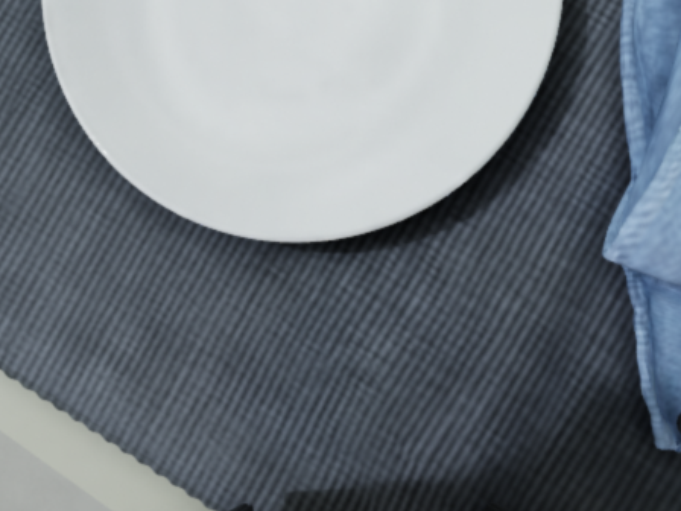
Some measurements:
camera-to-spot at pixel [218, 347] distance: 115 millimetres
the spot at pixel [303, 0] to the spot at pixel [321, 28] straight line: 9 millimetres
lens-to-spot at pixel [29, 330] distance: 120 millimetres
the spot at pixel [266, 391] distance to camera: 112 millimetres
